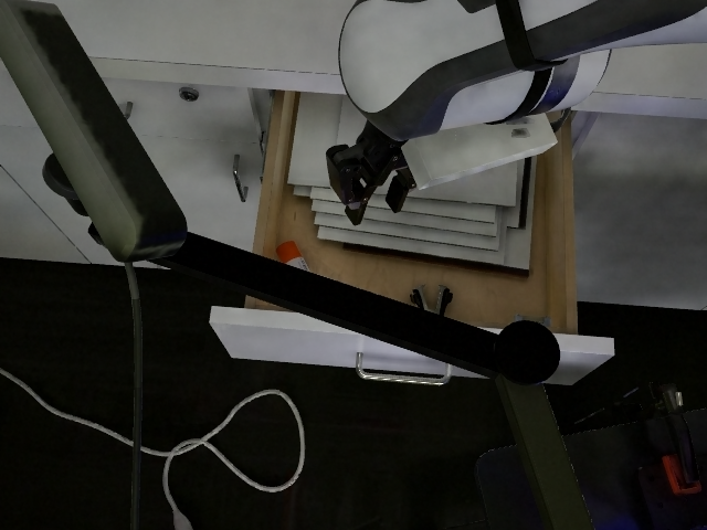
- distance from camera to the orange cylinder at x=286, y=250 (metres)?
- 0.9 m
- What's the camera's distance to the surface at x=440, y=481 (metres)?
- 1.5 m
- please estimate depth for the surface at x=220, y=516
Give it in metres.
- 1.5 m
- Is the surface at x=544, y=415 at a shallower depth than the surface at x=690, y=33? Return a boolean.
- false
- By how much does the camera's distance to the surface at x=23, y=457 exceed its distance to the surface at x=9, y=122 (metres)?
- 0.5 m
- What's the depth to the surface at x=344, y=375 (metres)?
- 1.6 m
